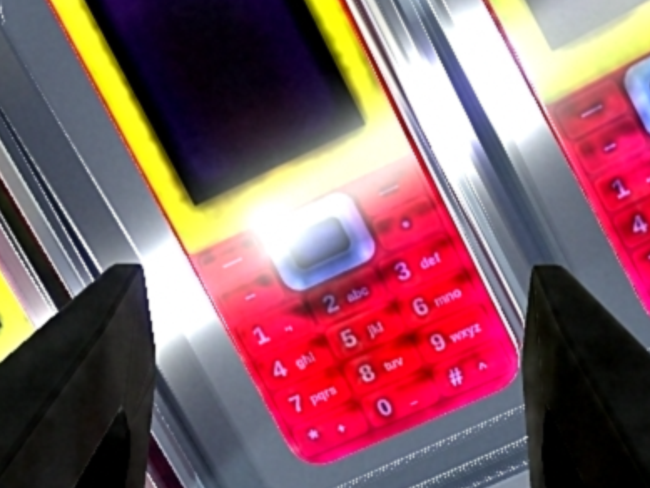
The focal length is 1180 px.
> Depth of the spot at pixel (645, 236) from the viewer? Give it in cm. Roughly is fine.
approx. 23 cm
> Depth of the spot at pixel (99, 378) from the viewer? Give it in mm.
approx. 100 mm
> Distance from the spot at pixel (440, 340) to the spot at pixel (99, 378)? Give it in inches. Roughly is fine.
approx. 6 in
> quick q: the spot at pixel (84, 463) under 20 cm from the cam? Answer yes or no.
yes
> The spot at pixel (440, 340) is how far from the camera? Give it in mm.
approx. 237 mm
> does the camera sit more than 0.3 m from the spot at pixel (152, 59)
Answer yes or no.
no
